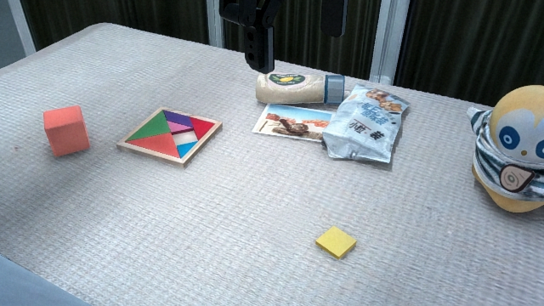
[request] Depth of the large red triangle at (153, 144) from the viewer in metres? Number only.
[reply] 0.720
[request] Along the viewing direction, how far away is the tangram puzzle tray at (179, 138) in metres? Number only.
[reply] 0.741
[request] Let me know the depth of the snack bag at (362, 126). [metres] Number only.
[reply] 0.717
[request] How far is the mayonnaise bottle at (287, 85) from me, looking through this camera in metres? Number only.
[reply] 0.805
